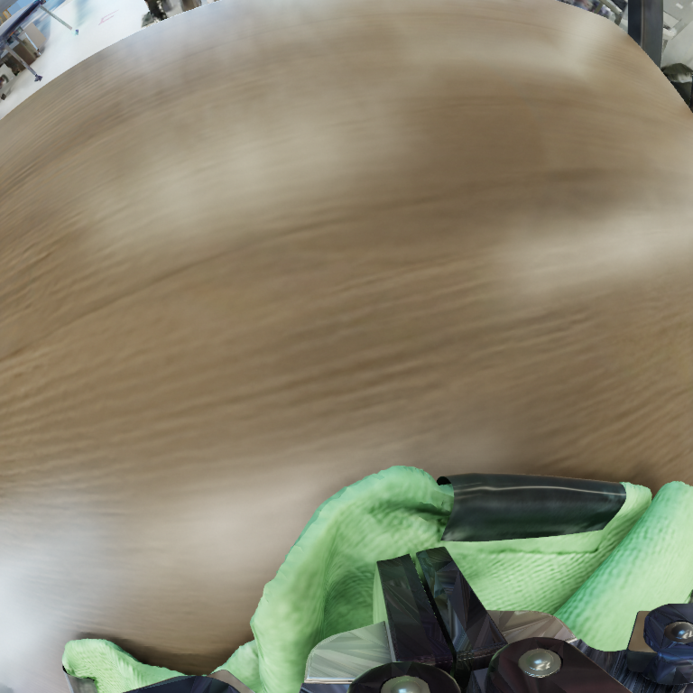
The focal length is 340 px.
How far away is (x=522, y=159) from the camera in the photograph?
82mm

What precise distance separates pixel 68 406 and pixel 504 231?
5.08 inches

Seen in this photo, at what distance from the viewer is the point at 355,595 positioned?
2.49 inches

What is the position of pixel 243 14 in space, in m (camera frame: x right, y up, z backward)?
(-0.046, 0.147, -0.095)

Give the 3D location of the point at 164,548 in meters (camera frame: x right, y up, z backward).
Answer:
(-0.047, -0.052, -0.068)

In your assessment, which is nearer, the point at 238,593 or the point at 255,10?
the point at 238,593

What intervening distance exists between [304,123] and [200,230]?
1.70 inches

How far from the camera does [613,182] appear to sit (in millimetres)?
82

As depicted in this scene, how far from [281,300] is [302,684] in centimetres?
7.2

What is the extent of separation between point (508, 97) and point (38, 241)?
17.0 centimetres

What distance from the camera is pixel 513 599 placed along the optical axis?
0.208 ft

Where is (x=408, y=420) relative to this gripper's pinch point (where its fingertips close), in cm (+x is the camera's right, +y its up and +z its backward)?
(0.0, 3.7, -0.9)

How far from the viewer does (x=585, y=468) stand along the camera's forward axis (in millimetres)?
70

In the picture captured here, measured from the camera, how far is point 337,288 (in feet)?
0.25

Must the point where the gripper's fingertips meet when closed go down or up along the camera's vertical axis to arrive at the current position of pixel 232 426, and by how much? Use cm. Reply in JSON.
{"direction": "up", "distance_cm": 3.5}

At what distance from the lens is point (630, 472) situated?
2.74 inches

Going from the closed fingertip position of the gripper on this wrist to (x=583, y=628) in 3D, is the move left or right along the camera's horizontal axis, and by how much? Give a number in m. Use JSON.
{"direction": "right", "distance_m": 0.040}

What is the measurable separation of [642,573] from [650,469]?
3.7 centimetres

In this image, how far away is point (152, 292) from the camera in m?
0.08

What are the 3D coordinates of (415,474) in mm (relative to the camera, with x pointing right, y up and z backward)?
(13, -25, -62)

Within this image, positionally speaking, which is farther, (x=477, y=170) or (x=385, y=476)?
(x=477, y=170)

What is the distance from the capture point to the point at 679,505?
0.05 metres

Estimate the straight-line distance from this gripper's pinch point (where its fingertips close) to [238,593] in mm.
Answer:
41

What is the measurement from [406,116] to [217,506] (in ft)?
0.38
